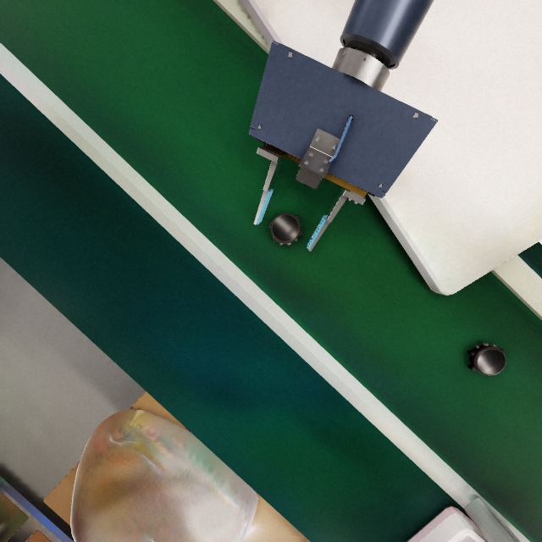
What's the z-distance of pixel (x=310, y=364) from the camera?
a. 17.2 cm
b. 33.0 cm
Answer: b. 33.0 cm
What's the z-distance of the black watch case near (x=288, y=230) from the camera?
a. 20.8 cm
b. 44.4 cm
c. 30.4 cm
Answer: c. 30.4 cm
What's the z-distance of pixel (x=528, y=311) from the camera?
a. 294.5 cm
b. 65.8 cm
c. 139.2 cm
d. 31.1 cm
Answer: d. 31.1 cm
